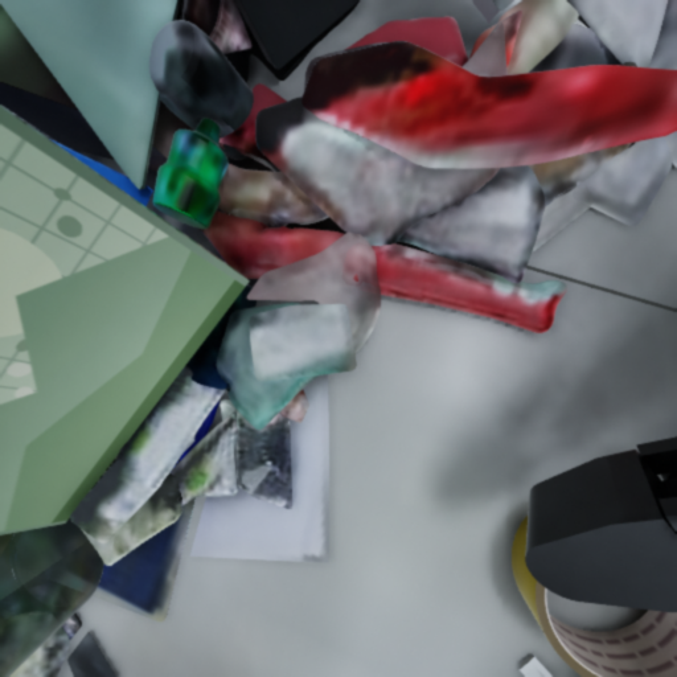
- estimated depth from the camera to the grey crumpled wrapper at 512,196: 0.168 m
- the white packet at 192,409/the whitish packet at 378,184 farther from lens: the white packet
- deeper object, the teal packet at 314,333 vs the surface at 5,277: the teal packet at 314,333
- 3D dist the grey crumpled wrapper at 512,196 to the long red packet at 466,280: 0.053 m
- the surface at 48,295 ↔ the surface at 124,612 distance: 0.244 m
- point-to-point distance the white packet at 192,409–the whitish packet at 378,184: 0.180 m
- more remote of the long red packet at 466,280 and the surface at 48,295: the long red packet at 466,280
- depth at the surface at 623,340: 0.180 m
